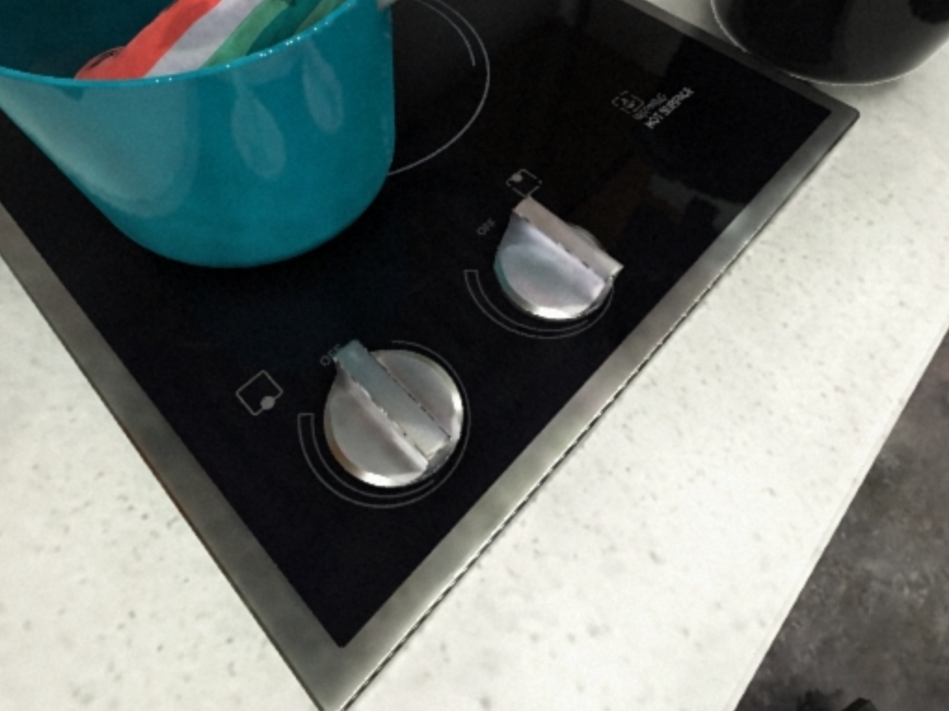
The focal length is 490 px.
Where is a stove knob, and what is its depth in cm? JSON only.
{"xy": [397, 412], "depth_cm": 12.8}
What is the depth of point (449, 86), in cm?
21.9
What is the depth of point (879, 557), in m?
0.939
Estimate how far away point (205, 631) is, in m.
0.127
